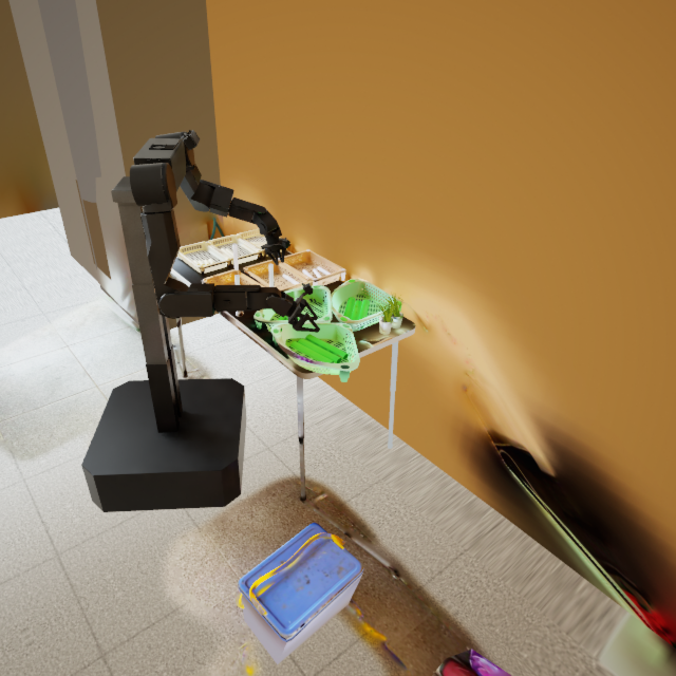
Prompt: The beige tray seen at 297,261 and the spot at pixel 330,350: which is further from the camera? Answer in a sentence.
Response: The beige tray seen at 297,261 is the farther one.

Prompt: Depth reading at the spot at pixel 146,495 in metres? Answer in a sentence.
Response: It's roughly 2.19 m from the lens.

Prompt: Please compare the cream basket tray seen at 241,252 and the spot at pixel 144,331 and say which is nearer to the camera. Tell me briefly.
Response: Closer: the spot at pixel 144,331

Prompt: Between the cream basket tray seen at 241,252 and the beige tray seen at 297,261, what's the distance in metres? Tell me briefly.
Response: approx 0.31 m

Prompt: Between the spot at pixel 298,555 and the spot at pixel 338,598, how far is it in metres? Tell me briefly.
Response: Roughly 0.19 m in a straight line.

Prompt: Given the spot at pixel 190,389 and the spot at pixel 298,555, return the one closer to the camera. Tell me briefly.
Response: the spot at pixel 298,555

